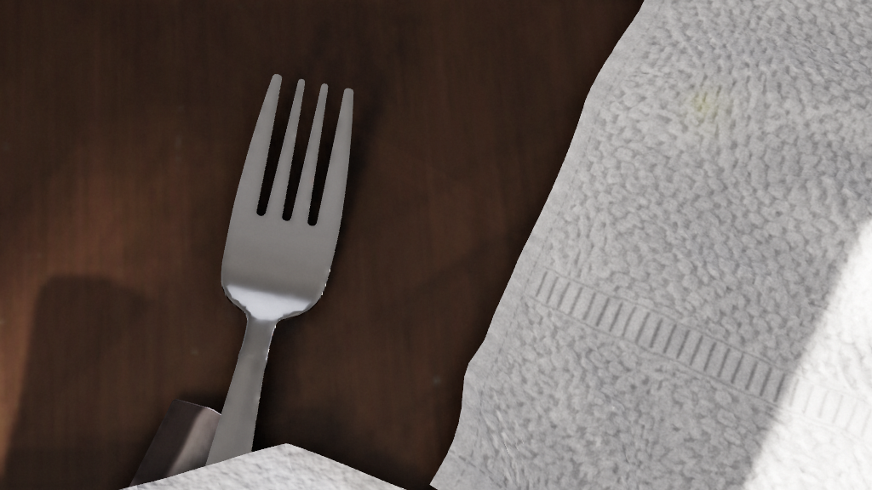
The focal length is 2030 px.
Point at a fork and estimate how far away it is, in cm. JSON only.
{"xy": [255, 270], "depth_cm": 51.6}
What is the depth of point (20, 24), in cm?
54.4
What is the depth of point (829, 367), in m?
0.516
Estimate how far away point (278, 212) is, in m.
0.522
